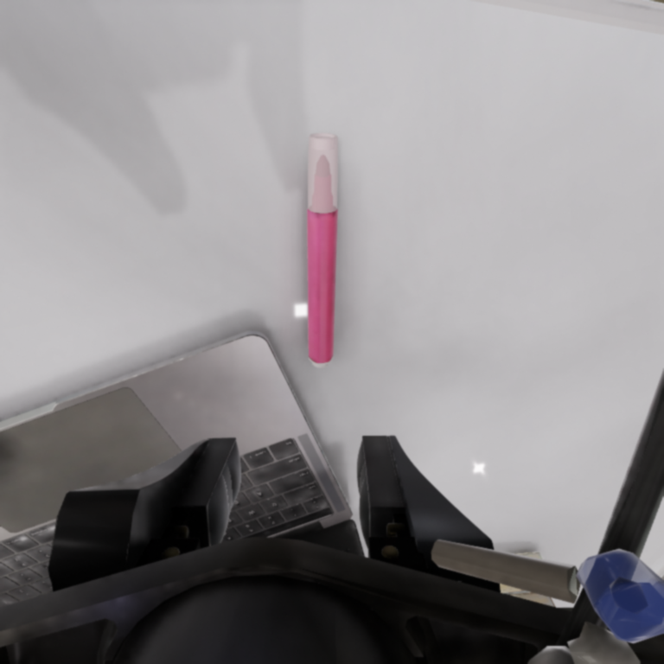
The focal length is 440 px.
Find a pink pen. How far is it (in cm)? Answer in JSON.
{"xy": [322, 229], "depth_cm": 21.3}
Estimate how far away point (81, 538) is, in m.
0.097
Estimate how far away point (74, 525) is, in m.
0.098
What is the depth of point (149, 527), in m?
0.108
